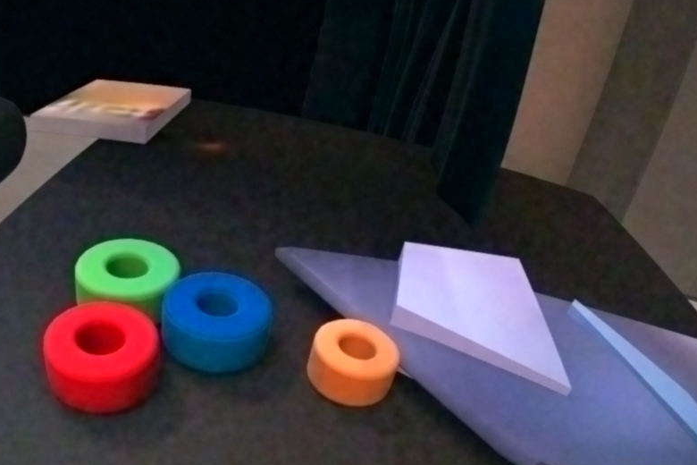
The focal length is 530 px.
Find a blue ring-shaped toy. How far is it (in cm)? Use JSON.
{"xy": [235, 333], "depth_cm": 15.7}
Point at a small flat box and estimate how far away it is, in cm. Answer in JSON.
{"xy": [120, 99], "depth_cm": 33.7}
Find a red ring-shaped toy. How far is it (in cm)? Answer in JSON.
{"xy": [88, 377], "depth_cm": 12.9}
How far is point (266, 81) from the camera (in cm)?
107.0
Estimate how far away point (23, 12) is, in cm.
94.8
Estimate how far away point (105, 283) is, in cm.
16.2
